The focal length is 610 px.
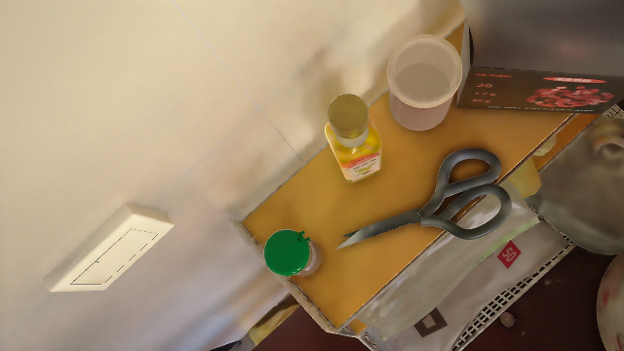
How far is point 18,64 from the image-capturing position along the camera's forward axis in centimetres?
26.3

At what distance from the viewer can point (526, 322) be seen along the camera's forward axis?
3.089ft

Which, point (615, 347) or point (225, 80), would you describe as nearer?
point (225, 80)

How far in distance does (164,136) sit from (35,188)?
0.093 m

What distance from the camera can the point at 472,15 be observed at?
0.496 metres

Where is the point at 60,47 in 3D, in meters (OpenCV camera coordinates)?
(-0.113, -0.058, 0.273)

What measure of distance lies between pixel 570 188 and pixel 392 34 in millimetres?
393

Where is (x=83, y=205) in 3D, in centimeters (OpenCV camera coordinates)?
(-15.2, 2.0, 40.5)

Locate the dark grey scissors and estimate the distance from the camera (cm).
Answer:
(471, 184), 62.8 cm

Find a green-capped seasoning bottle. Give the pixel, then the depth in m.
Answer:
[290, 257], 0.540 m

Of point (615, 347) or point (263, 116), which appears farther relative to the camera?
point (615, 347)

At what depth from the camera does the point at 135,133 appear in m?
0.380

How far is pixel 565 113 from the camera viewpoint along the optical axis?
2.097 feet

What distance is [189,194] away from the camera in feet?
1.742

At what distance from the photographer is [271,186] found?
27.53 inches

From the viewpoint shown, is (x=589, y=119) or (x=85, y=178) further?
(x=589, y=119)

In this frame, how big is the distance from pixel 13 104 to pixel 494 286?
0.753 metres

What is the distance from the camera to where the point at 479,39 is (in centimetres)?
51.1

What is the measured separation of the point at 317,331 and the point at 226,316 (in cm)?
27.0
